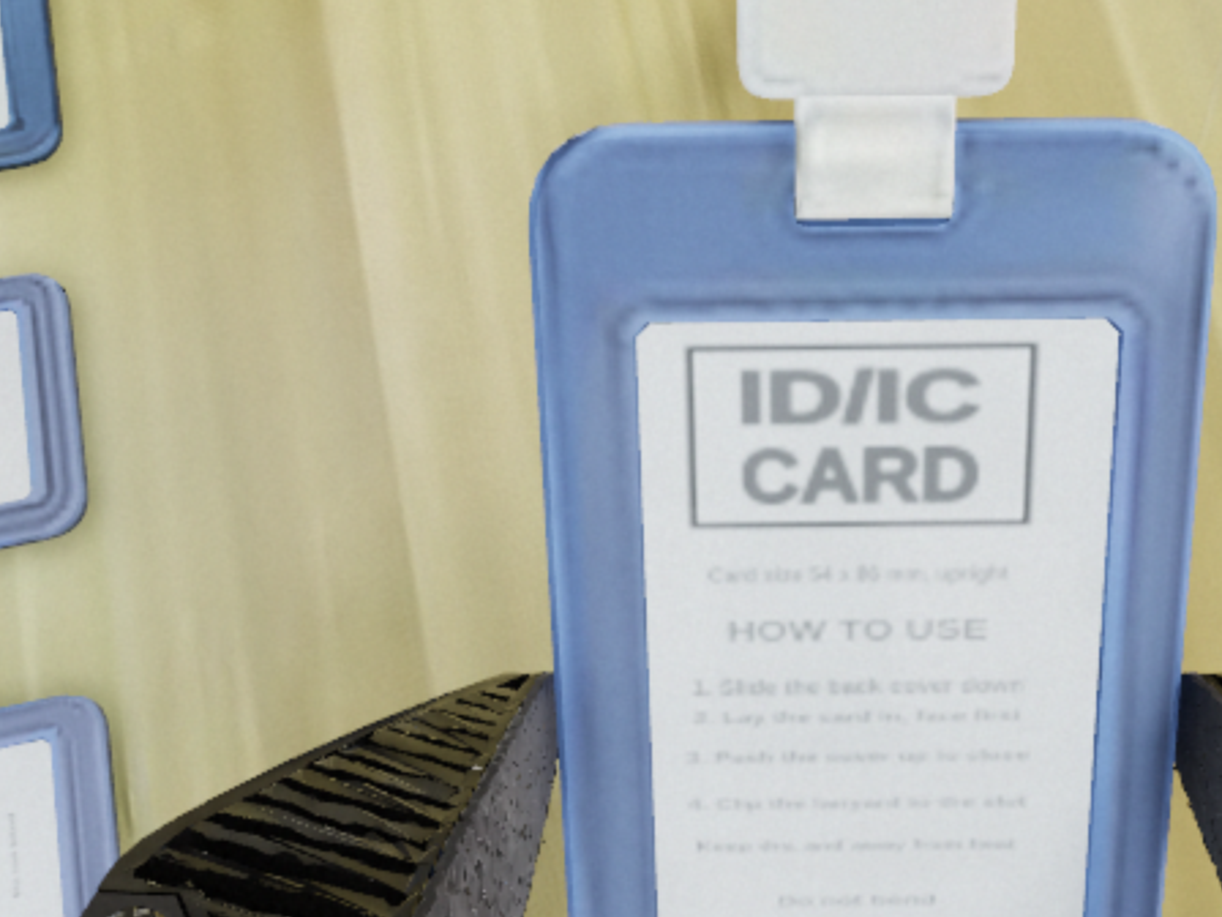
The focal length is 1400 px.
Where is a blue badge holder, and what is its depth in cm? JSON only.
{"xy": [792, 631], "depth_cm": 15.1}
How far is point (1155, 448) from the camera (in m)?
0.145
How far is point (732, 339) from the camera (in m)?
0.142
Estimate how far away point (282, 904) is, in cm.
10.8
